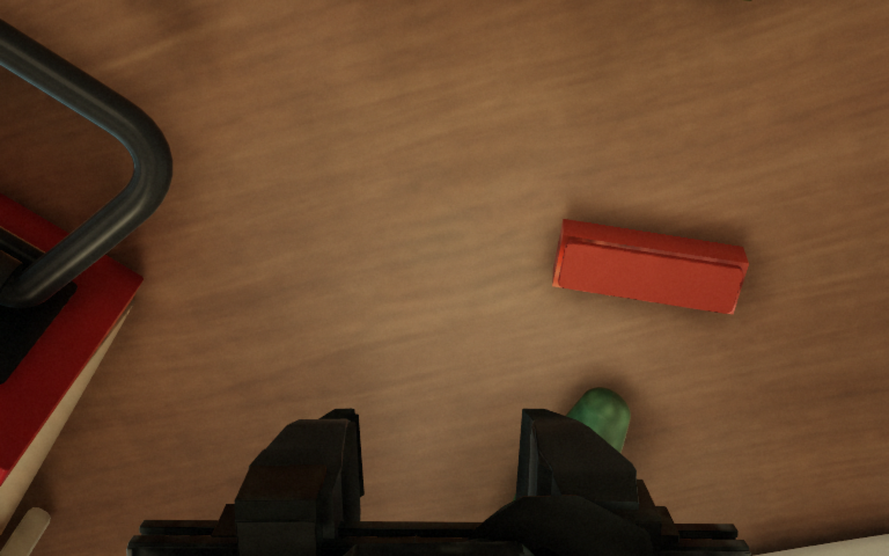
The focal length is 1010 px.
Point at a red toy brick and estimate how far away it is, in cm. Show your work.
Pixel: (578, 258)
Endpoints: (556, 252), (743, 281)
Apparent span = √((743 - 556)² + (281 - 252)²) = 189 px
True span ≈ 4.7 cm
Distance from the camera = focal length × true span / apparent span = 1010 × 4.7 / 189 = 25.1 cm
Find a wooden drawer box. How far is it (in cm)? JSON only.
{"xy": [23, 532], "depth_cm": 32.1}
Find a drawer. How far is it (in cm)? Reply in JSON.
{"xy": [61, 343], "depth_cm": 25.0}
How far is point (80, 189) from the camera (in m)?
0.276
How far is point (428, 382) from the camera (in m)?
0.295
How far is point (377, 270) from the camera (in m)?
0.279
